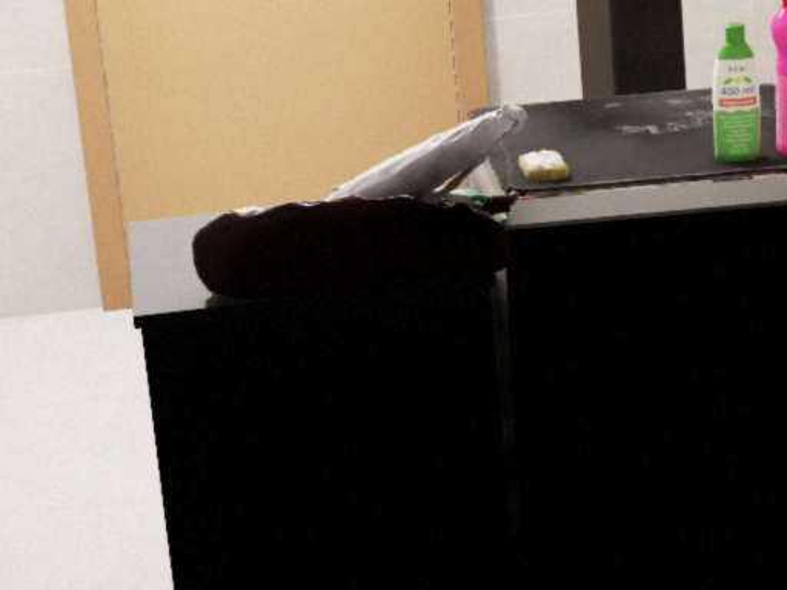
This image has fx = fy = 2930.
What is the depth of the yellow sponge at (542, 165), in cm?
472.4
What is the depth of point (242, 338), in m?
4.45
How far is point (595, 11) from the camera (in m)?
5.43
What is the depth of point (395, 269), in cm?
443.1
